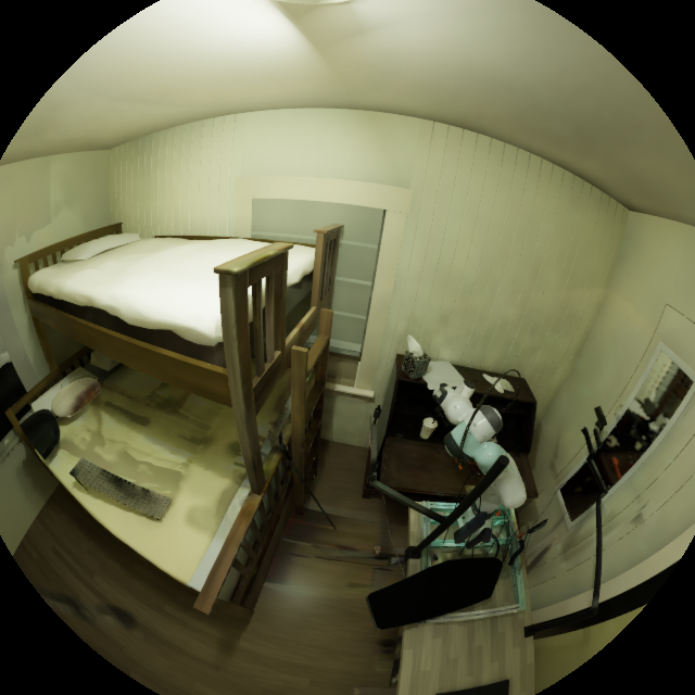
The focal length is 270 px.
How far is the black elongated case at (480, 577) from where the picture was taken in metres? Roughly is fine. Number only.
0.8

So how much further back is the spot at pixel (378, 192) than the spot at pixel (514, 534), then in metres? Roughly is fine. Number only.
0.4

How far does the spot at pixel (253, 588) lie from the point of view of this shot in metres? Roughly is fine. Number only.
1.0

Work out how far the spot at pixel (386, 464) is from the camera's viewpoint. [metres] Roughly is fine. Number only.
1.3

distance from camera to the spot at pixel (350, 576) in metres? Roughly is fine. Number only.
1.4

Distance of the spot at pixel (286, 485) from the lens in metres? Roughly is fine. Number only.
1.4

What's the length of the vector from the spot at pixel (386, 464) to the black elongated case at (480, 577) in metres? Roughly is fine. Number only.
0.8

What is the Euclidean distance between the spot at pixel (514, 534) and the spot at pixel (286, 485) in metres? Roughly is fine. Number only.
1.3

